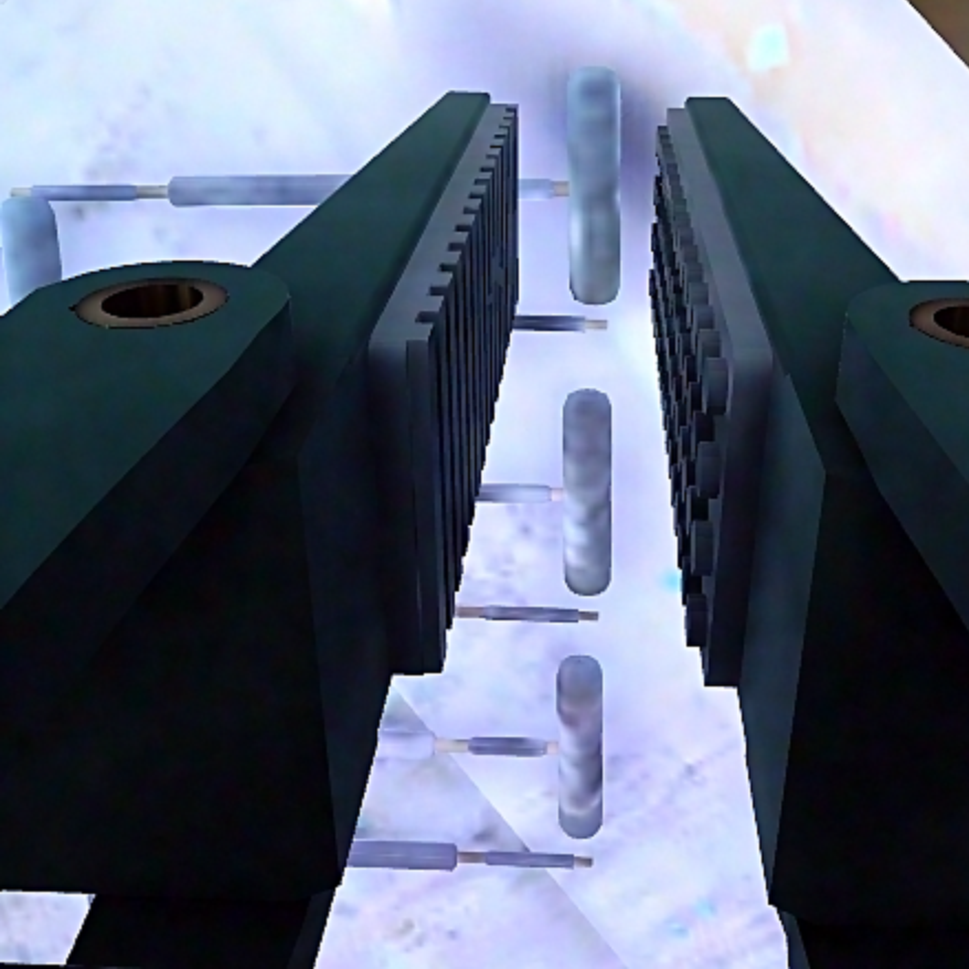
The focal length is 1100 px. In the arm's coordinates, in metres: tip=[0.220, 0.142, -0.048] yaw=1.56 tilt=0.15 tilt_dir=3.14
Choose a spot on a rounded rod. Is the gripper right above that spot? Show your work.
Rounded rod: pixel (590, 137)
Where the gripper would land: (587, 189)
Gap right in the image ≈ 0.000 m
Gap up in the image ≈ 0.006 m
Image right, in the arm's axes = (cos(yaw), sin(yaw)) = (cos(1.56), sin(1.56)) = (0.011, 1.000)
Image up, in the arm's axes = (-sin(yaw), cos(yaw)) = (-1.000, 0.011)
Move = gap right × image right + gap up × image up = 0.000 × (0.011, 1.000) + 0.006 × (-1.000, 0.011) = (-0.006, 0.000) m
Target = tip + move = (0.220, 0.142) + (-0.006, 0.000) = (0.214, 0.142) m
Distance to move = √((-0.006)² + 0.000²) = 0.006 m
Lined up (within 0.02 m)? 0.006 < 0.02, so yes
